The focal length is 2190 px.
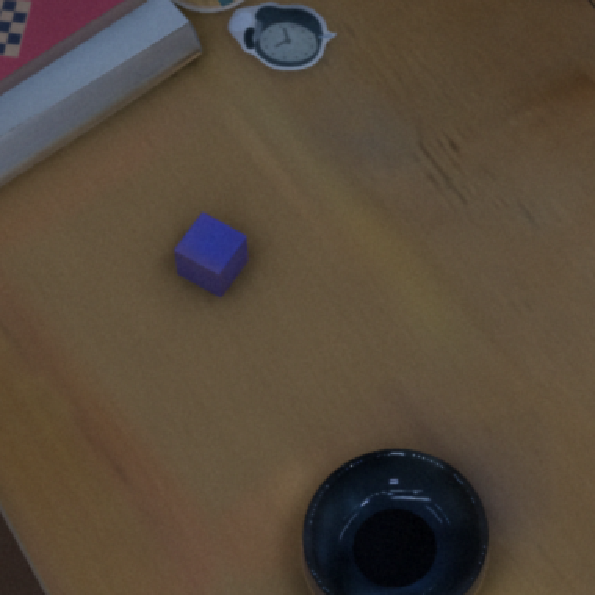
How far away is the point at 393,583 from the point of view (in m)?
1.12

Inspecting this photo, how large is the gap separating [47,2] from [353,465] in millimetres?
327

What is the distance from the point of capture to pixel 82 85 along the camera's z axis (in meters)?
1.24

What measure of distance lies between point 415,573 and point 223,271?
198 mm

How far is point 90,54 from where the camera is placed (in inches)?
49.16

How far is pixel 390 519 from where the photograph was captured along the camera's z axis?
1.13 m

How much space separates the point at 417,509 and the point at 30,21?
356mm

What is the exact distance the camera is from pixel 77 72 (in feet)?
4.08

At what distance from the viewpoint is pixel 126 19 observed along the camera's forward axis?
1.26 m

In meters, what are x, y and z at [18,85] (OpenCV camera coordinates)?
(-0.158, -0.120, 1.238)

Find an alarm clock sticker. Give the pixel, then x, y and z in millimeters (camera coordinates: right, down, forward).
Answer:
[281,49], at (-10, -146, 1287)

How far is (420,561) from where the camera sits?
112.3 cm

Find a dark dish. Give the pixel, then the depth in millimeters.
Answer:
(403, 570), 1121 millimeters

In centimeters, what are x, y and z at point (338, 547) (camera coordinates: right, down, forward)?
(2.1, 12.8, 112.6)

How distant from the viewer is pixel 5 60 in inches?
48.22
